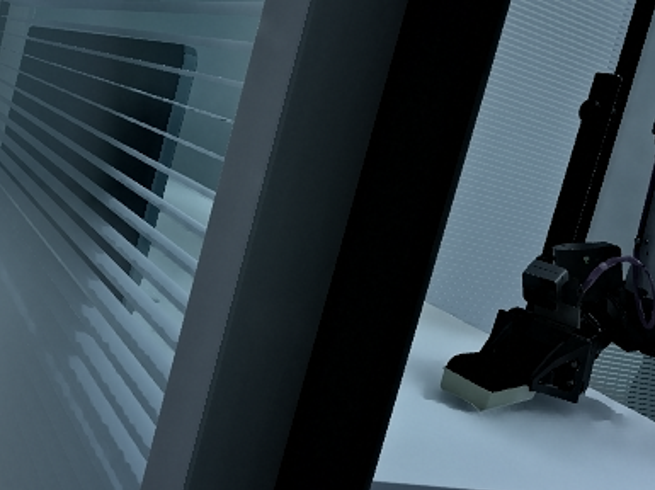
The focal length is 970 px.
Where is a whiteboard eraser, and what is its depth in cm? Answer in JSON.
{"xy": [495, 385], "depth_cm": 89.0}
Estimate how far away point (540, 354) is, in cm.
102.4
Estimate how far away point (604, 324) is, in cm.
108.5
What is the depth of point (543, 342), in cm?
101.4
